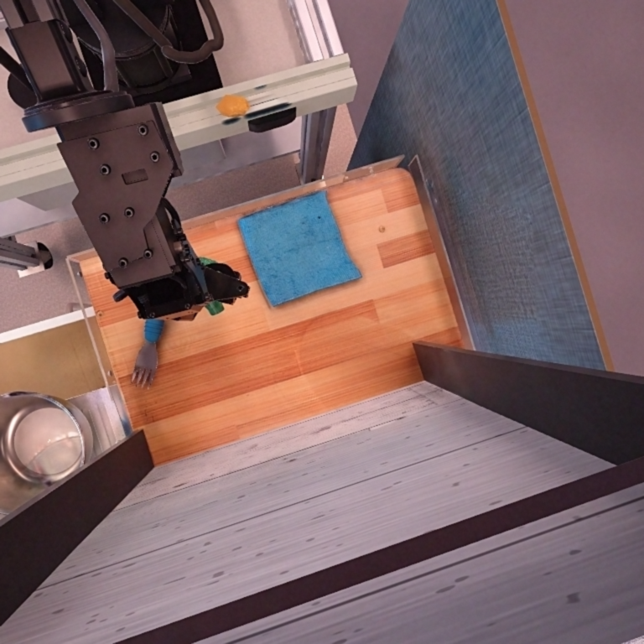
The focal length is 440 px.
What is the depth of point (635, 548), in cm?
15.1
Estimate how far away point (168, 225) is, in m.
0.24
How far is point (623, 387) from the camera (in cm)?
18.0
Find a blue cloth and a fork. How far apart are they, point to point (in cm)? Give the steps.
Blue cloth: pixel (287, 264), depth ≈ 50.0 cm
Fork: pixel (153, 329), depth ≈ 48.3 cm
Offset in the image plane ≈ 16.4 cm
Depth offset = 50.0 − 48.3 = 1.7 cm
Distance = √(offset in the image plane² + depth offset²) = √(16.4² + 1.7²) = 16.5 cm
